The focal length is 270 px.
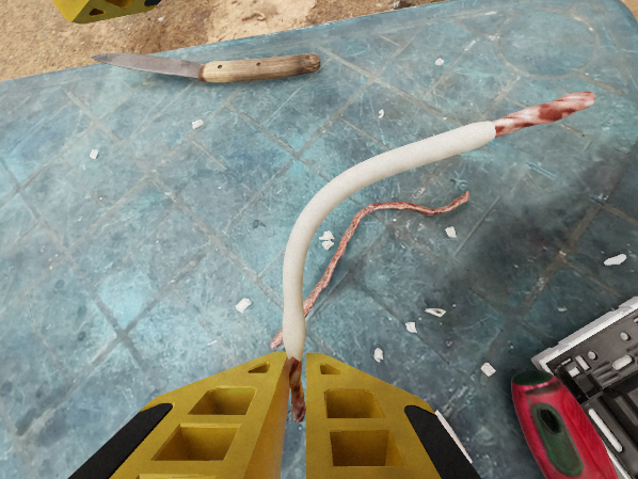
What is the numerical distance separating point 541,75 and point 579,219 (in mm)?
116

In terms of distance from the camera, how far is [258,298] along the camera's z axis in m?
0.189

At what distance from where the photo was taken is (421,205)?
18.9 centimetres

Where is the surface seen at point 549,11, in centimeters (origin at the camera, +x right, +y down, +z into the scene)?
(19.2, -19.0, 21.3)

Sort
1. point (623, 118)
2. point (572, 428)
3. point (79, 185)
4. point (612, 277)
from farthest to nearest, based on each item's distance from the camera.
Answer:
1. point (79, 185)
2. point (623, 118)
3. point (612, 277)
4. point (572, 428)

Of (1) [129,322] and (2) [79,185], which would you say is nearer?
(1) [129,322]

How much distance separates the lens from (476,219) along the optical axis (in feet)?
0.597

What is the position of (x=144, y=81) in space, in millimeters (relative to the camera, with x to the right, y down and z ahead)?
(-170, -156, 255)

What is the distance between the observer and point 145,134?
0.782ft

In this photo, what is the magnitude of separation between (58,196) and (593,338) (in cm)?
39.3

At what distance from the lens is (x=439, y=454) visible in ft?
0.151

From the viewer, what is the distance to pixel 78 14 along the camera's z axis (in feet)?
0.383

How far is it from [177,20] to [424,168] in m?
1.866

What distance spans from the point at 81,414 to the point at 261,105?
25.8 centimetres

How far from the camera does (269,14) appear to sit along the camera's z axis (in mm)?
1327

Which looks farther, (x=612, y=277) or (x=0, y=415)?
(x=0, y=415)

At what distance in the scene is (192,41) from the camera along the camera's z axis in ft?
4.432
